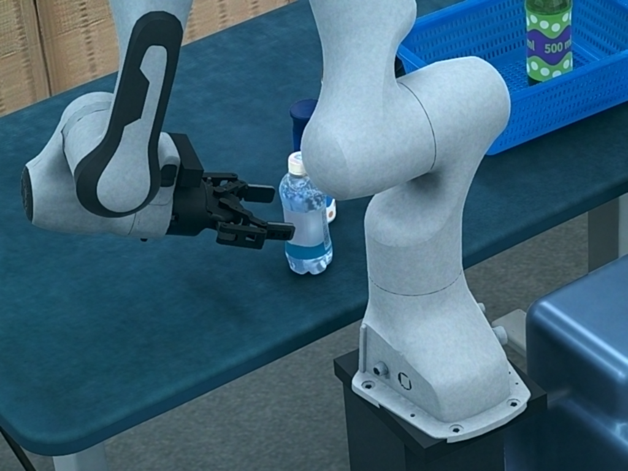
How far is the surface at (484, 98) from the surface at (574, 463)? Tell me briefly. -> Looks like 52 centimeters.
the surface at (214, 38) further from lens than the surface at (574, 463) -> yep
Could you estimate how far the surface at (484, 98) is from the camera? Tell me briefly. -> Depth: 241 centimeters.
